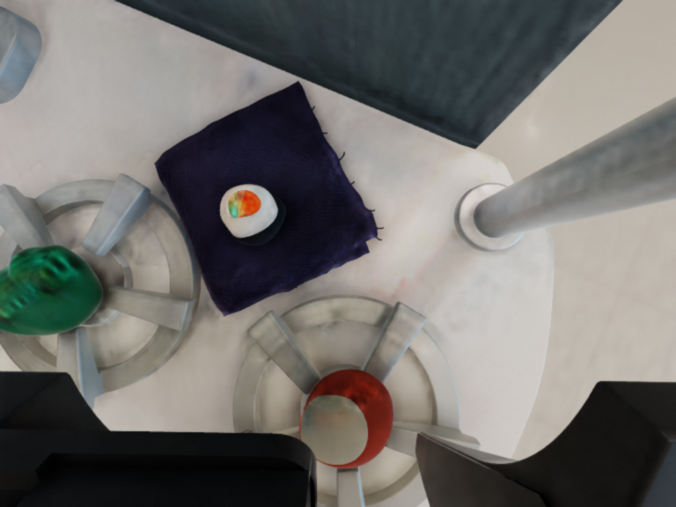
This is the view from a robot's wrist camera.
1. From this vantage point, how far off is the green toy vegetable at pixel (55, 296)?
around 0.154 meters
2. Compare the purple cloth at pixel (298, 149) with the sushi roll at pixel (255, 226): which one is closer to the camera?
the sushi roll
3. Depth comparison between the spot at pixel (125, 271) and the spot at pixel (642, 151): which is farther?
the spot at pixel (125, 271)
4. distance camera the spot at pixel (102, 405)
around 0.197 meters
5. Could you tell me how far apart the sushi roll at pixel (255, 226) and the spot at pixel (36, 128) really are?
around 0.174 meters
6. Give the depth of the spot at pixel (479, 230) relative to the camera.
around 0.185 meters
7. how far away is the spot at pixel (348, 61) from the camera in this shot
around 0.176 meters
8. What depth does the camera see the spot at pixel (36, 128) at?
around 0.208 meters
